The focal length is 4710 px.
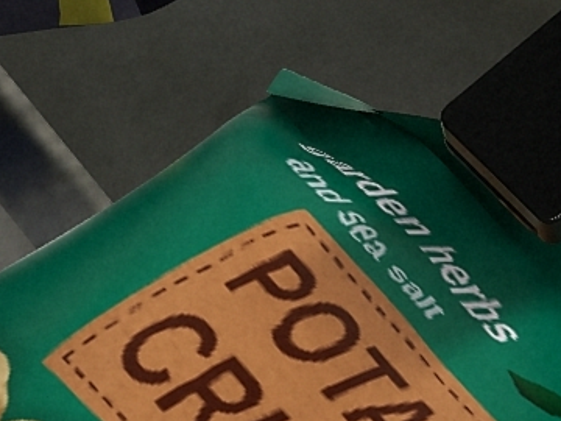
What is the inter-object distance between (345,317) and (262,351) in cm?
1.3

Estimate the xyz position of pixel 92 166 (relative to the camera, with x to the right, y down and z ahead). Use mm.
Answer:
(-33, -8, 823)

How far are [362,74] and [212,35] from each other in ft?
0.091

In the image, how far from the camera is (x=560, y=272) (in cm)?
63.7

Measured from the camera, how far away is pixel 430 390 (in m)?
0.608

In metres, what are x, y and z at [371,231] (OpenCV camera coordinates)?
(0.012, 0.003, 0.628)

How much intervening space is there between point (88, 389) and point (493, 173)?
0.218 ft

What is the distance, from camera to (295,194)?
2.061 feet

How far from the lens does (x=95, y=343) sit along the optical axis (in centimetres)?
60.8

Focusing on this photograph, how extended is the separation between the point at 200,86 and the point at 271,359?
0.233 m

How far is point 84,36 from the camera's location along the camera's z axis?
83.9 centimetres

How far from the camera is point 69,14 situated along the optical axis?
2.224 ft

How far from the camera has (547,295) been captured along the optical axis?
63.4cm

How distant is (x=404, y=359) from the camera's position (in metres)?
0.611

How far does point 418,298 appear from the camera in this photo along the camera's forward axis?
2.038ft

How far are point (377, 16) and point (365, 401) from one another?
250 mm

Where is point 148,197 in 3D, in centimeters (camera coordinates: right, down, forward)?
(-1.8, -0.2, 62.8)
